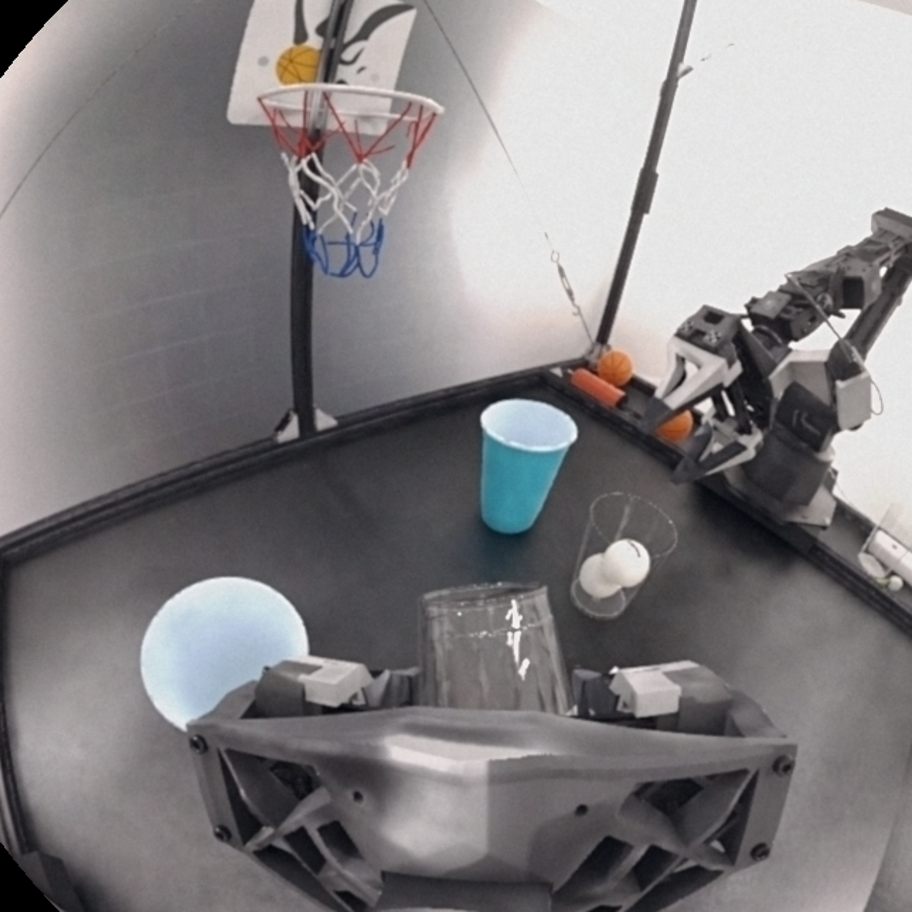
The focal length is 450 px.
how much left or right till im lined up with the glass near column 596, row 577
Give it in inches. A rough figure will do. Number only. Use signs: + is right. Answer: +3
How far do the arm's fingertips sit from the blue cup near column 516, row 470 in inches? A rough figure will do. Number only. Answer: 9
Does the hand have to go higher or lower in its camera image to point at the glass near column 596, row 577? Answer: up
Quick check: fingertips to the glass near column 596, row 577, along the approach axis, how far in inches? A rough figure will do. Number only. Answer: 6
